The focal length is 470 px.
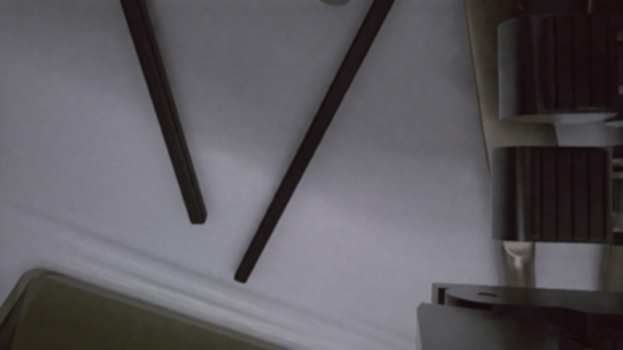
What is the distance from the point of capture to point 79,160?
0.520ft

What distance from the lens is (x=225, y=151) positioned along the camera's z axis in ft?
0.506

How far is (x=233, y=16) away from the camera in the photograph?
0.126 metres

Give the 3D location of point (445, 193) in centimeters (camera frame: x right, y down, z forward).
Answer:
(4.7, 0.7, 16.3)

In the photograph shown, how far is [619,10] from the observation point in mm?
119

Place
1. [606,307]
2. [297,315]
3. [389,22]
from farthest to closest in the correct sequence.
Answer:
[297,315] > [389,22] > [606,307]

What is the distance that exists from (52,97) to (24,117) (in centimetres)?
1.3

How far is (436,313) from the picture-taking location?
6.2 centimetres

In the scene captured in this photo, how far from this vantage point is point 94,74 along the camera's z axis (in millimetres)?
138

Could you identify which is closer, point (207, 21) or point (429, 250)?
point (207, 21)

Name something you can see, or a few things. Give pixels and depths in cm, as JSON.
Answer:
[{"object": "black chopstick", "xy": [296, 170], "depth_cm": 15.2}]

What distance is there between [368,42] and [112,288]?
0.154m

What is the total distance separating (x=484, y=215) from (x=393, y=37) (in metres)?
0.078

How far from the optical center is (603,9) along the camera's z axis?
0.390ft

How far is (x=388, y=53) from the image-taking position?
132 millimetres

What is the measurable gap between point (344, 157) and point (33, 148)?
0.340 ft

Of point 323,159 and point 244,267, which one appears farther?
point 244,267

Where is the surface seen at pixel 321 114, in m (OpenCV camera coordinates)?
(0.003, -0.018, 0.139)
